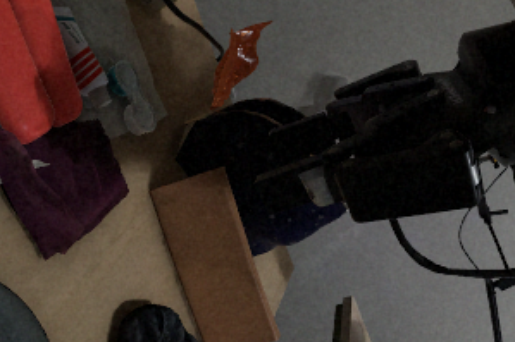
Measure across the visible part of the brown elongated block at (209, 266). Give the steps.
Real size ~ 6.6 cm
Opposite edges: (179, 276), (251, 253)
Apparent size = sqrt((251 - 179)**2 + (276 - 253)**2) = 76 px
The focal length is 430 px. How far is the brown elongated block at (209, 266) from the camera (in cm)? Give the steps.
Distance = focal length * real size / apparent size = 430 * 6.6 / 76 = 37.3 cm
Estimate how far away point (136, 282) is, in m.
0.31
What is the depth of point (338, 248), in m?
1.47
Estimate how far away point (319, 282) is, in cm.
154.2
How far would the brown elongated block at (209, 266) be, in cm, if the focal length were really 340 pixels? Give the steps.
Distance = focal length * real size / apparent size = 340 * 6.6 / 76 = 29.5 cm
